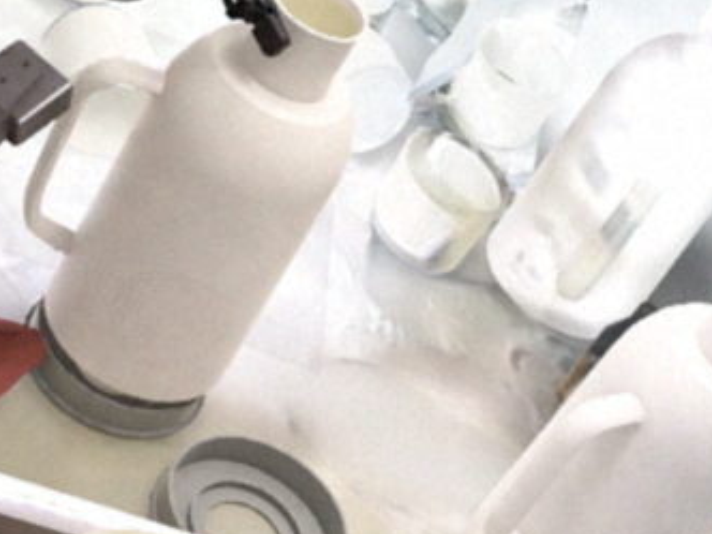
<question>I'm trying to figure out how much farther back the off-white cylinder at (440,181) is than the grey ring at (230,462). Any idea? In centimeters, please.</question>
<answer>29 centimeters.</answer>
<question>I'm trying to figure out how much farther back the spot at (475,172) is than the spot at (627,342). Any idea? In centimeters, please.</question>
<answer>32 centimeters.</answer>
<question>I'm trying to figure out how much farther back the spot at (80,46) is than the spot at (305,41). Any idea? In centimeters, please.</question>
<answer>30 centimeters.</answer>
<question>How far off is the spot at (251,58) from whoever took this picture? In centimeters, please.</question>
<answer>Looks like 117 centimeters.</answer>
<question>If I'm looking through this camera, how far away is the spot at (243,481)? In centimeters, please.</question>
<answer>I'd say 131 centimeters.</answer>
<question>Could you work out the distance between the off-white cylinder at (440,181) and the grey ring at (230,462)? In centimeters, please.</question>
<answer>I'd say 38 centimeters.</answer>
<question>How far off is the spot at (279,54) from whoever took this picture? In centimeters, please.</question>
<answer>It's about 116 centimeters away.</answer>
